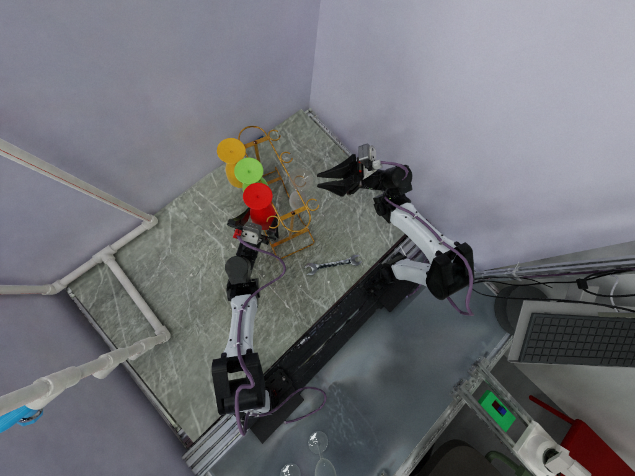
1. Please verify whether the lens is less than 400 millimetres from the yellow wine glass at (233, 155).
no
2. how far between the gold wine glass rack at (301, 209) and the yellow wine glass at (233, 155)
236 millimetres
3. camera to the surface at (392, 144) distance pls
947 millimetres
